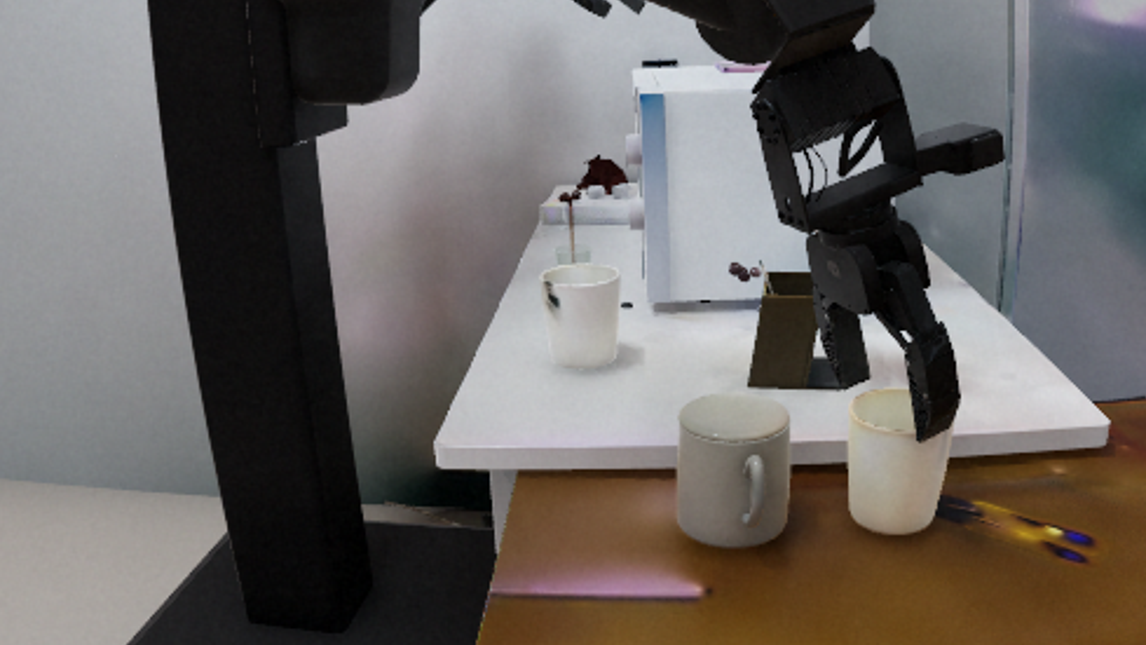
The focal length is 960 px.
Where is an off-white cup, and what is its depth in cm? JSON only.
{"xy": [882, 439], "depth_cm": 63.8}
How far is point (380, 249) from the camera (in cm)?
205.2
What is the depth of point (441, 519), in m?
2.12
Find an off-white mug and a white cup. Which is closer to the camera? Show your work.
Off-white mug: at (751, 491), depth ≈ 65.4 cm
White cup: at (575, 336), depth ≈ 94.3 cm
Compare the depths: 65.4 < 94.3
Closer to the camera: off-white mug
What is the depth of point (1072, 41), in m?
1.13
